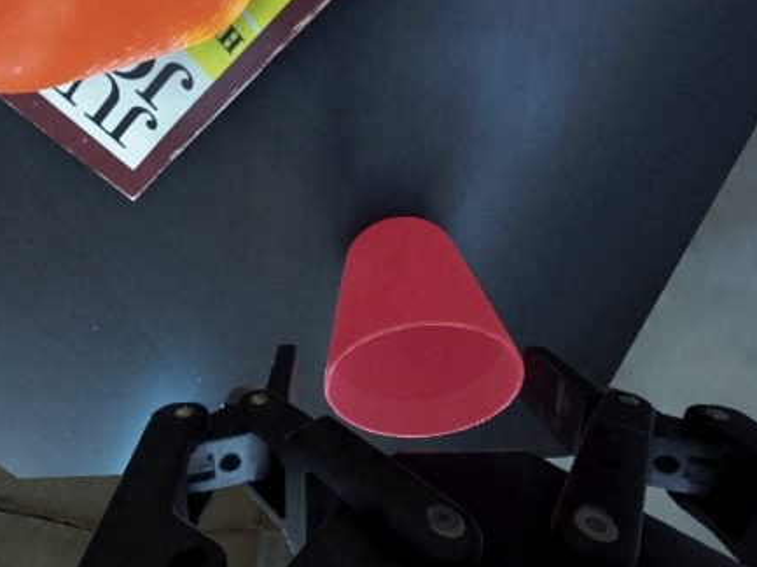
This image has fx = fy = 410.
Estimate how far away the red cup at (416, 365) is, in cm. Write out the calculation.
True size ≈ 9.6 cm
Edges: (348, 251), (456, 431)
Apparent size = √((456 − 348)² + (431 − 251)²) = 210 px
Depth = focal length × true size / apparent size = 410 × 9.6 / 210 = 18.7 cm
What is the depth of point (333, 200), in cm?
20.0
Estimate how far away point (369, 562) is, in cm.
6.6
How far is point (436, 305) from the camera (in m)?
0.140
